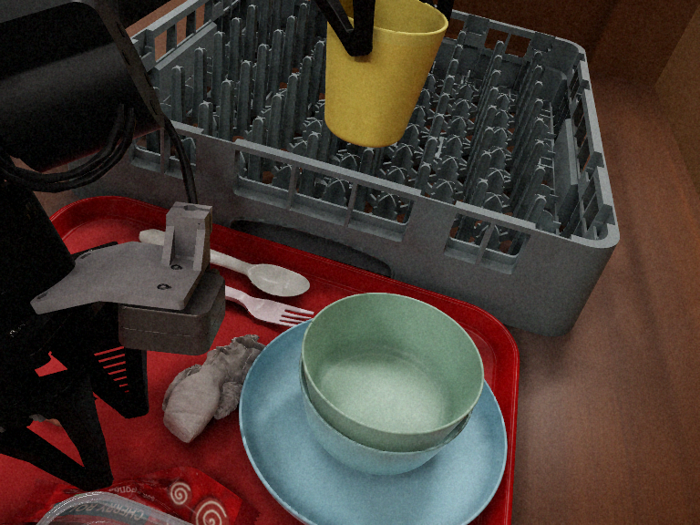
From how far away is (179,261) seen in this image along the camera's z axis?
29.3 centimetres

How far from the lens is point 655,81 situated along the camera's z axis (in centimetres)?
105.5

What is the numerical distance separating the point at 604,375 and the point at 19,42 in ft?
1.577

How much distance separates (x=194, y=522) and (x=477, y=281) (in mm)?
294

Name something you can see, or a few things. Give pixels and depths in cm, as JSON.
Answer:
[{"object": "crumpled white napkin", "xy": [194, 413], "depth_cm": 39.1}, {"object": "white spoon", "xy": [283, 281], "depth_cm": 52.1}, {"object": "light blue bowl", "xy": [357, 454], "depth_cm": 36.7}, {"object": "white fork", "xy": [253, 306], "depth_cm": 49.2}]

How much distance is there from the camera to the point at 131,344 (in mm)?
271

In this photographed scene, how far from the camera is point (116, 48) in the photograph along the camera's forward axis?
0.243 metres

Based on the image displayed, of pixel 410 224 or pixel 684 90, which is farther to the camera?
pixel 684 90

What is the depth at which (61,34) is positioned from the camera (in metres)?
0.235

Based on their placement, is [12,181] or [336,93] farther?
[336,93]

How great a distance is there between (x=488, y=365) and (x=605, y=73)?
0.785 meters

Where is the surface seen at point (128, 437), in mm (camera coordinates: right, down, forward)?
(-144, 114, 392)

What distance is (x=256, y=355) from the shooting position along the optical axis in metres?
0.437

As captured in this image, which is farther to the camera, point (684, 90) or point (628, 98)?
point (628, 98)

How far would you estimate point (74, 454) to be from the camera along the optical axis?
1.239 feet

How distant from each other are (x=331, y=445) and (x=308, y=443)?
3.2 cm

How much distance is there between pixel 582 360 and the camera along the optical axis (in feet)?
1.715

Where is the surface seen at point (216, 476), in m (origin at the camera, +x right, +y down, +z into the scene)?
(-0.085, 0.136, 0.383)
